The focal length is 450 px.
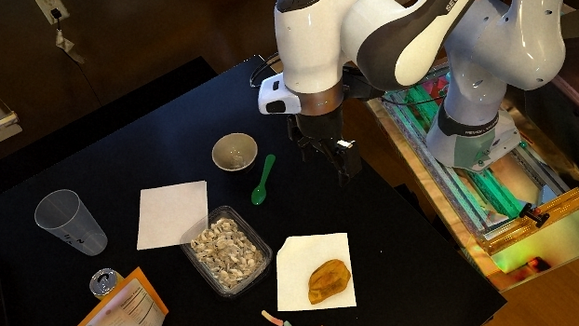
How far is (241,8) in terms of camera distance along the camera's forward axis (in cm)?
199.8

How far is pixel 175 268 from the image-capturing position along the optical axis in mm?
1017

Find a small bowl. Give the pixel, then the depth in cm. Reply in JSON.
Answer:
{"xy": [220, 153], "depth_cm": 114.3}

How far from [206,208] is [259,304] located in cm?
27.6

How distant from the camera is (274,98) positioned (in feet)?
2.170

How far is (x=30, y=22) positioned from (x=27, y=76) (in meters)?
0.214

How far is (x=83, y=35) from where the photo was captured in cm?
166.1

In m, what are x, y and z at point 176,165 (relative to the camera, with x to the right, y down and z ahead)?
(-0.298, 0.006, 1.182)

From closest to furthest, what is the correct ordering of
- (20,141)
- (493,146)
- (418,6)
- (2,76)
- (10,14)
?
(418,6) < (493,146) < (10,14) < (2,76) < (20,141)

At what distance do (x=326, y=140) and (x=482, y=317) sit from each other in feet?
1.662

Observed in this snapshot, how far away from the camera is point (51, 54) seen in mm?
1638

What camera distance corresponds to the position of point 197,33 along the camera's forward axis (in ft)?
6.391

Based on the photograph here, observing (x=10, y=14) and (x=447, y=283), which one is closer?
(x=447, y=283)

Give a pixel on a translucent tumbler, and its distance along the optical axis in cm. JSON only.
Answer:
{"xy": [62, 208], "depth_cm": 99.1}

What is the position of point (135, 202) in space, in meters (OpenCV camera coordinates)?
(-0.388, 0.099, 1.128)

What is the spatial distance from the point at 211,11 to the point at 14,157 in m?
0.959

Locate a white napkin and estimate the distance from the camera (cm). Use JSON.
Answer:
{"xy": [170, 220], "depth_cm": 108.6}

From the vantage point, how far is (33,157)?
1.618m

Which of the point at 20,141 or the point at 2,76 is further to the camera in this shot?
the point at 20,141

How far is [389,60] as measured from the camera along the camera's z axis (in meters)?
0.540
